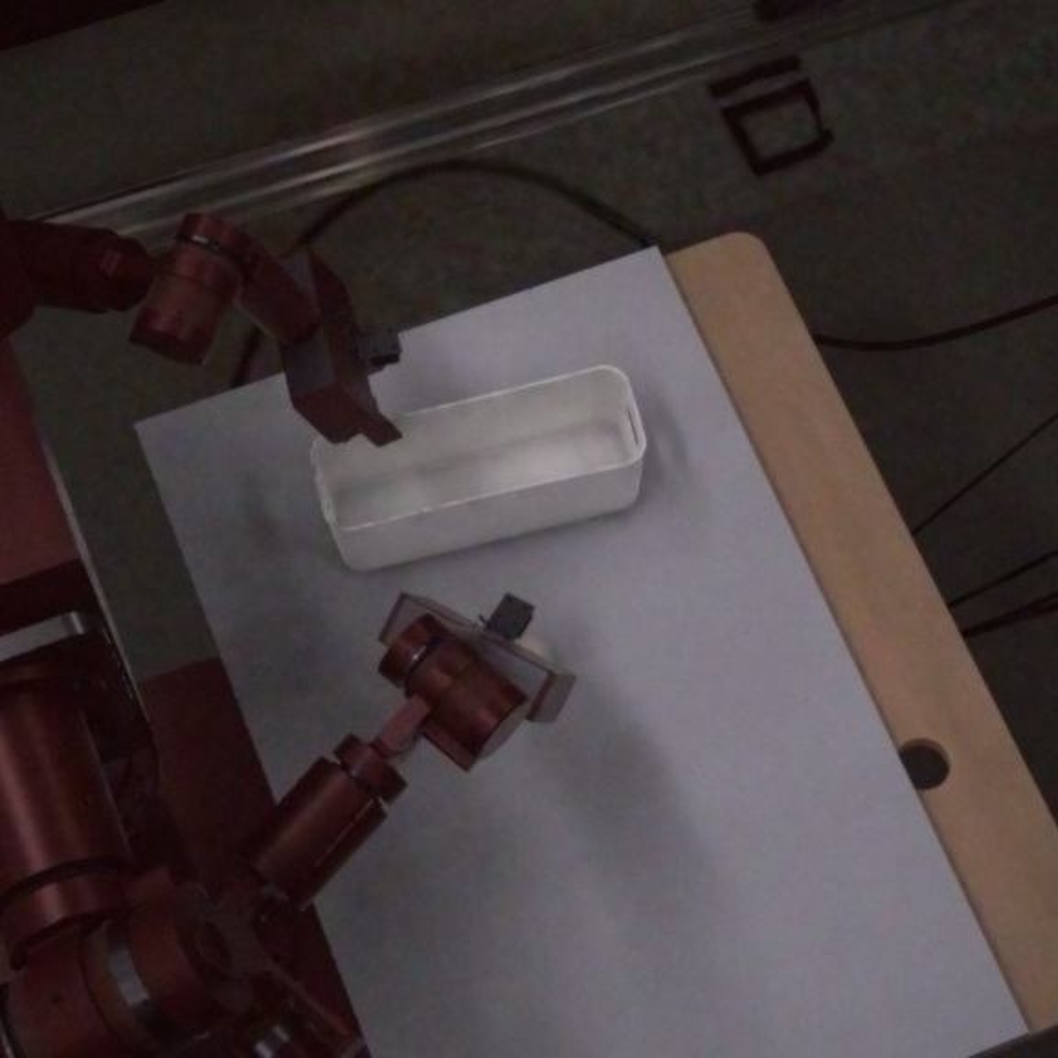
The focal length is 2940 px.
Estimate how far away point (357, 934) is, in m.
2.398
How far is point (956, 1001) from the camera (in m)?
2.379
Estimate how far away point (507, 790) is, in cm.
245.6
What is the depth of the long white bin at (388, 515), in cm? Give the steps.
True size ≈ 28.6 cm
Edge pixels: (321, 508), (642, 429)
Size in pixels = √((642 − 321)² + (508 − 429)²) = 331 px
Distance = focal length × true size / size in pixels = 2940 × 28.6 / 331 = 254.0 cm
